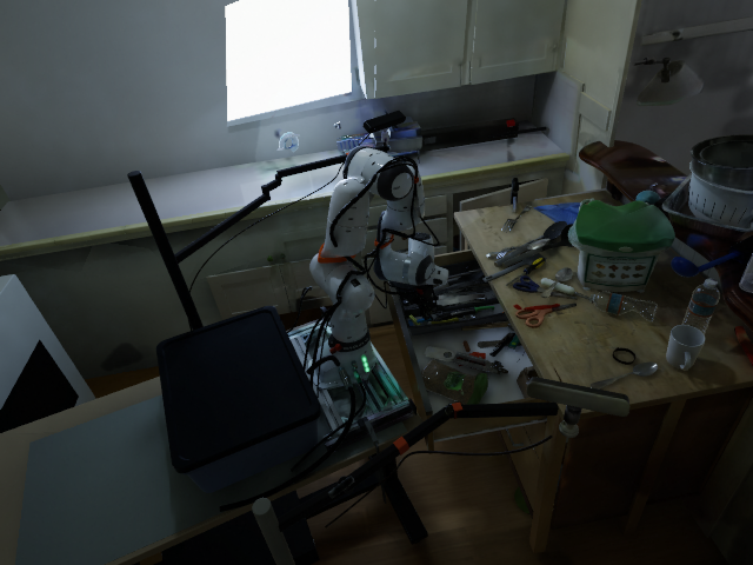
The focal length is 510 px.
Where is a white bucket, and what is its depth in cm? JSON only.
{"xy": [630, 251], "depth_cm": 150.2}
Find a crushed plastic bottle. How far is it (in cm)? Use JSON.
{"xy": [647, 310], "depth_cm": 150.0}
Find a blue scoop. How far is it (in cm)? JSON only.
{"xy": [735, 253], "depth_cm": 146.2}
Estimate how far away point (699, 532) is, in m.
1.898
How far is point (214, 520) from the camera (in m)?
1.324
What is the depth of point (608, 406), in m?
0.906
